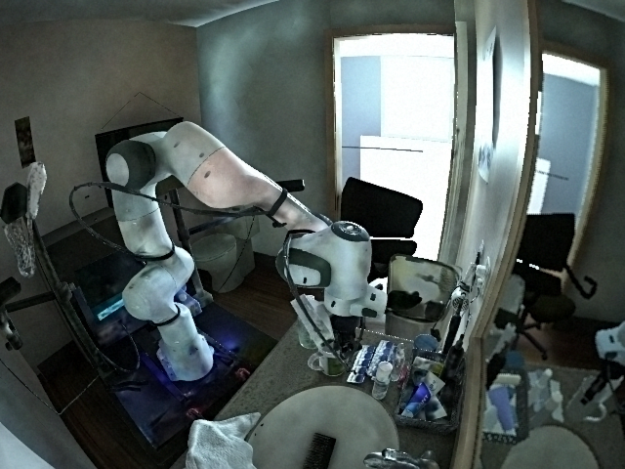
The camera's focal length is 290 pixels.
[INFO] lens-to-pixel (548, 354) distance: 247 millimetres
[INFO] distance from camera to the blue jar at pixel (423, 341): 752 millimetres
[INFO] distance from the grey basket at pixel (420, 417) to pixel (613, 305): 581 millimetres
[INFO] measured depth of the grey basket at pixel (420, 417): 578 millimetres
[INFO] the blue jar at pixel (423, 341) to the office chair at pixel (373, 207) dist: 1467 millimetres
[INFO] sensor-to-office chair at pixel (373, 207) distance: 2123 millimetres
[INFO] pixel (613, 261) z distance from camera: 155 millimetres
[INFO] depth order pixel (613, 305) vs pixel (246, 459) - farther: pixel (246, 459)
